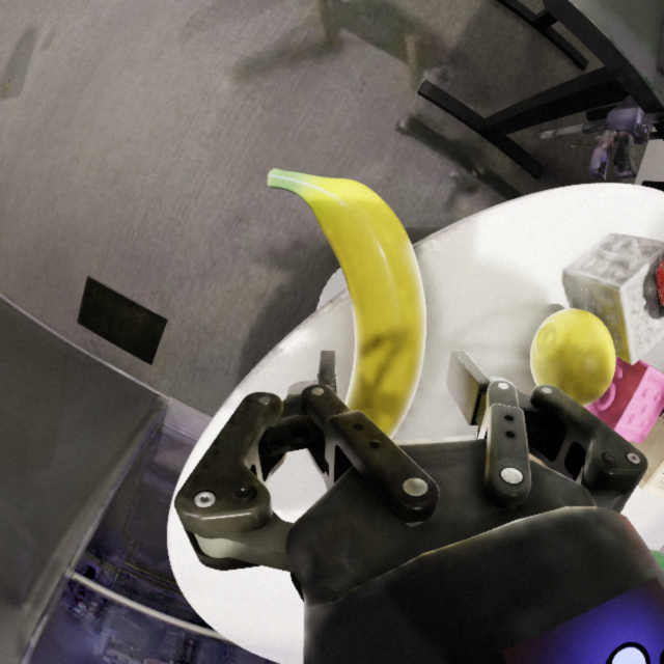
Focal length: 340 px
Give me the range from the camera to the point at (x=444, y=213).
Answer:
1171 millimeters, roughly.
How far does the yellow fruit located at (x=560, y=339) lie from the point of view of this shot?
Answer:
Somewhere near 155 millimeters.
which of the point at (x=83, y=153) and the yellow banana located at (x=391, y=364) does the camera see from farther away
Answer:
My answer is the point at (x=83, y=153).
